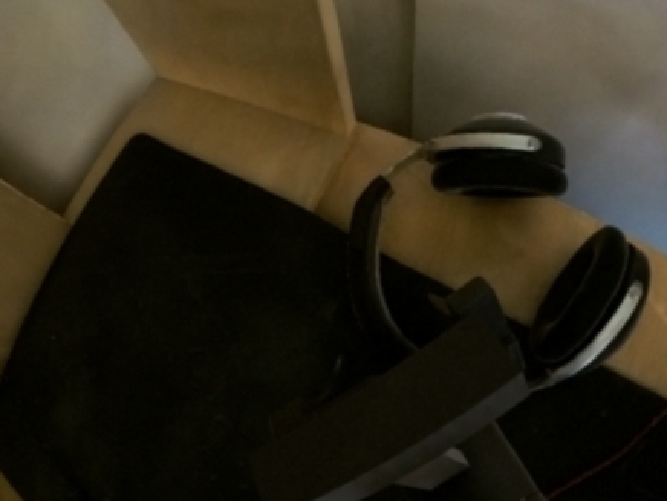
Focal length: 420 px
(1) How far away from the viewer does the headphones located at (514, 144) sit (m)? Digits only.
Solution: 0.247
(2) Would you say the point at (282, 442) or the point at (380, 495) is farther from the camera?
Solution: point at (380, 495)
(3) Tell me which of the point at (603, 34) and the point at (343, 327) is more distant from the lens.
Solution: point at (603, 34)
(4) What distance is the point at (586, 396) from the camera at (m)? Digits only.
Solution: 0.280
(5) Camera distance of the point at (508, 419) (m)? Digits only.
Solution: 0.286
